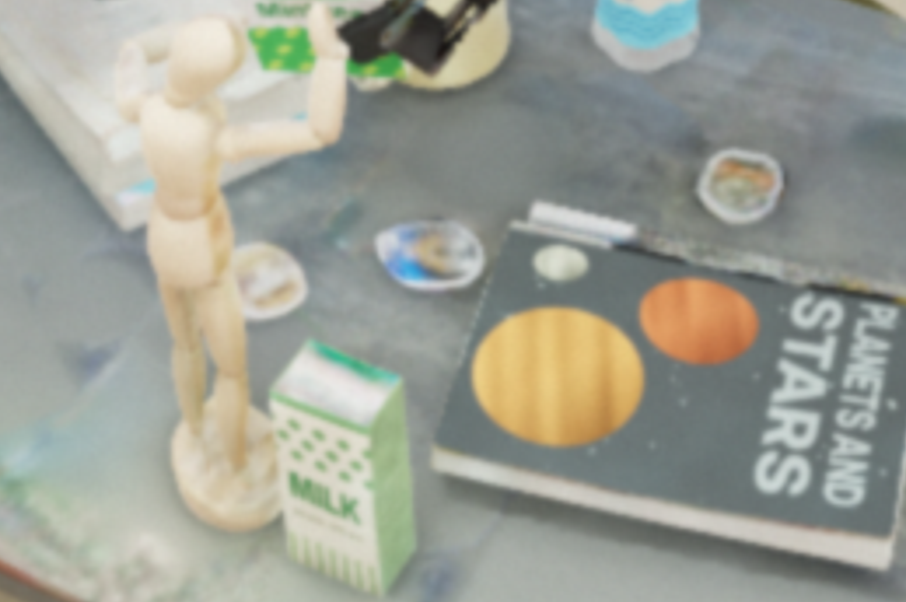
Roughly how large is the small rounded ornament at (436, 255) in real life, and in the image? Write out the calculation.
Physical size ≈ 5.7 cm
Endpoints: (382, 255), (481, 255)
Apparent size = 481 − 382 = 99 px
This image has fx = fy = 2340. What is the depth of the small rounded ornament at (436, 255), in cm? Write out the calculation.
Depth = focal length × physical size / apparent size = 2340 × 5.7 / 99 = 134.7 cm
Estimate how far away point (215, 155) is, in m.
1.037
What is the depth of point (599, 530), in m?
1.186
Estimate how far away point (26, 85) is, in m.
1.408
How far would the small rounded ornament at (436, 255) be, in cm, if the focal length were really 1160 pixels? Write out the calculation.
Depth = focal length × physical size / apparent size = 1160 × 5.7 / 99 = 66.8 cm
